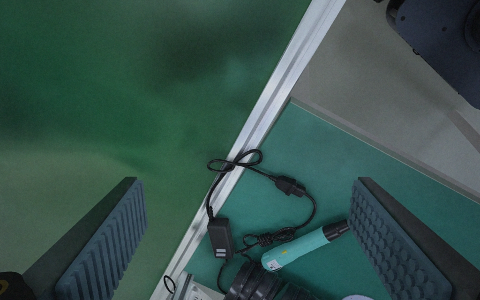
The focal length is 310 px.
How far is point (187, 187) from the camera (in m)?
0.678
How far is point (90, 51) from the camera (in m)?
0.550
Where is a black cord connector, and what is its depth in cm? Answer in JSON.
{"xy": [284, 185], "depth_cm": 59.6}
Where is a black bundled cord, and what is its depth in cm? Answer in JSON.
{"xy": [261, 238], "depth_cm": 68.0}
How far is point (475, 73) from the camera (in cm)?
95.7
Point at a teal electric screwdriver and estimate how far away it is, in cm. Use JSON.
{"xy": [320, 235], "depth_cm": 63.5}
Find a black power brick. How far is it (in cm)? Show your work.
Pixel: (220, 245)
Edge pixels: (209, 235), (231, 230)
Apparent span = sqrt((231 - 209)^2 + (235 - 230)^2) = 23 px
Physical span: about 5.0 cm
Distance = focal length * physical span / apparent span = 310 * 5.0 / 23 = 67.4 cm
